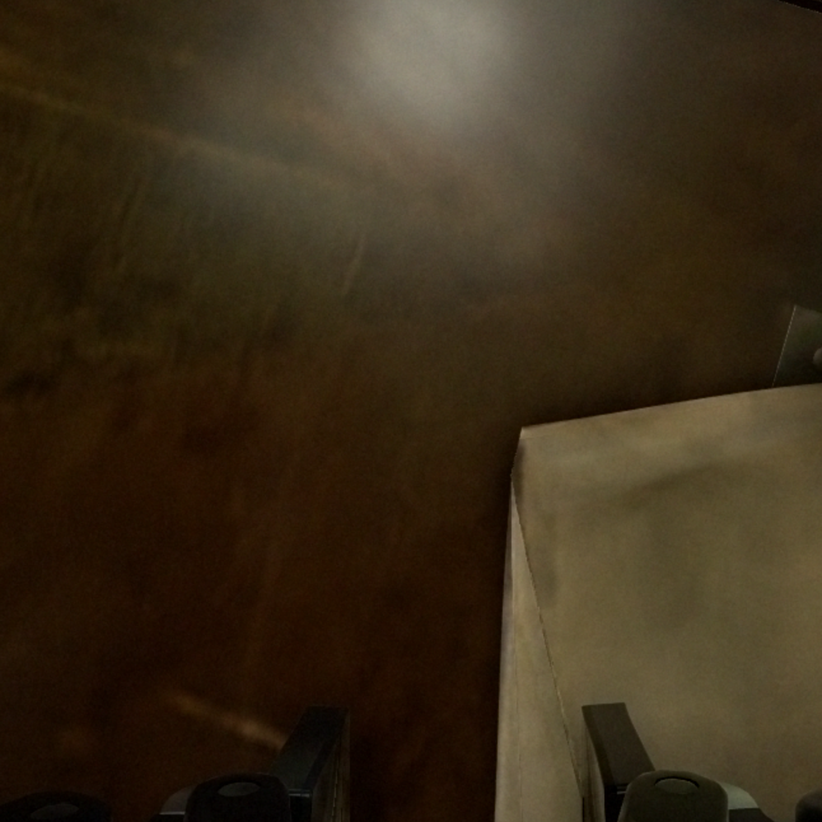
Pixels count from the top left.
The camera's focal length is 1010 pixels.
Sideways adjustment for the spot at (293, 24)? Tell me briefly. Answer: Something like 3.5 centimetres to the left.
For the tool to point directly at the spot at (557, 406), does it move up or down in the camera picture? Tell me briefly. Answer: Camera frame says up.
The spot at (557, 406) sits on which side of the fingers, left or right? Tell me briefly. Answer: Going by the photo, right.
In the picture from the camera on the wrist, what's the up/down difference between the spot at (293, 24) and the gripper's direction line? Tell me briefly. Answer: That's 13.2 centimetres up, gripper frame.
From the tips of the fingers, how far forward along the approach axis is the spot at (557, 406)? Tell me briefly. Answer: The spot at (557, 406): 2.7 centimetres.
